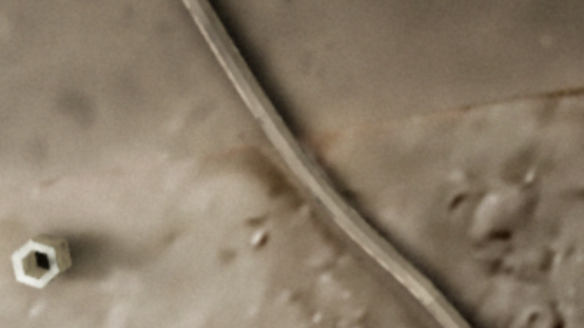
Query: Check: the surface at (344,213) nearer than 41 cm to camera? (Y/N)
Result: Y
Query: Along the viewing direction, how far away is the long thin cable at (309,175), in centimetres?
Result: 30.7 cm
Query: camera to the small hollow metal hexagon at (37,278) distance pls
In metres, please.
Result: 0.282 m
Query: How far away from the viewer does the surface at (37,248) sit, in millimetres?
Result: 280 mm
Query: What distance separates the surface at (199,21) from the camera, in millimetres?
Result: 302 mm
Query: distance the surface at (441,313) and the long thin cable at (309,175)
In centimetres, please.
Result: 9.2 cm
